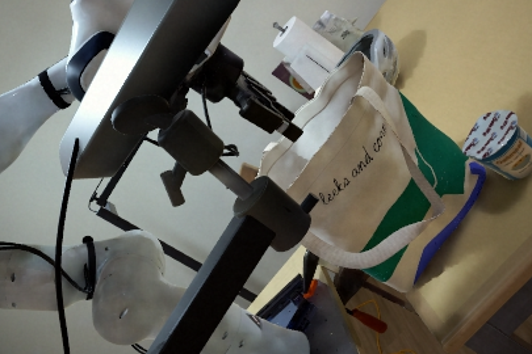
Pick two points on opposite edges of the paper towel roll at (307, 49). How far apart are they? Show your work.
Real span ≈ 13.7 cm
Edge pixels: (293, 68), (319, 34)
Span in the image = √((319 - 293)² + (68 - 34)²) = 43 px
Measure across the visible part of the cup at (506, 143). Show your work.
Real span ≈ 8.5 cm
Edge pixels: (492, 169), (517, 124)
Span in the image = √((517 - 492)² + (169 - 124)²) = 51 px
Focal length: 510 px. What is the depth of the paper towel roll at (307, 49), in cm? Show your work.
Distance from the camera = focal length × real span / span in the image = 510 × 13.7 / 43 = 162.5 cm
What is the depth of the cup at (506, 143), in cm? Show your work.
Distance from the camera = focal length × real span / span in the image = 510 × 8.5 / 51 = 85.0 cm
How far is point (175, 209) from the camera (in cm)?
221.0
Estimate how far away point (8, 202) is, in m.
2.181
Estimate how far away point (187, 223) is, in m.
2.236
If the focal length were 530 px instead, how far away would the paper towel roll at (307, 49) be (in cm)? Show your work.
Distance from the camera = focal length × real span / span in the image = 530 × 13.7 / 43 = 168.9 cm
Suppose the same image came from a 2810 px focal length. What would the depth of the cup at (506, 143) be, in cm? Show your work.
Distance from the camera = focal length × real span / span in the image = 2810 × 8.5 / 51 = 468.3 cm
